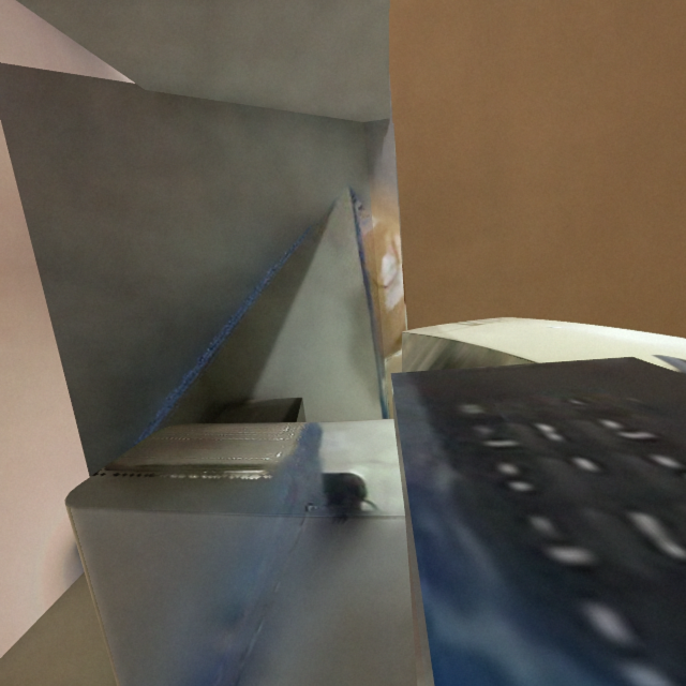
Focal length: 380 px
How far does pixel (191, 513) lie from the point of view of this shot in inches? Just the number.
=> 11.5
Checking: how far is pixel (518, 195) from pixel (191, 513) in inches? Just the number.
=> 41.8
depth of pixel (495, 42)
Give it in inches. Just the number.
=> 37.0
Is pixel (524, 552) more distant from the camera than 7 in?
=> Nope.
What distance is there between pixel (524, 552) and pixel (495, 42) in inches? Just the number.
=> 48.1
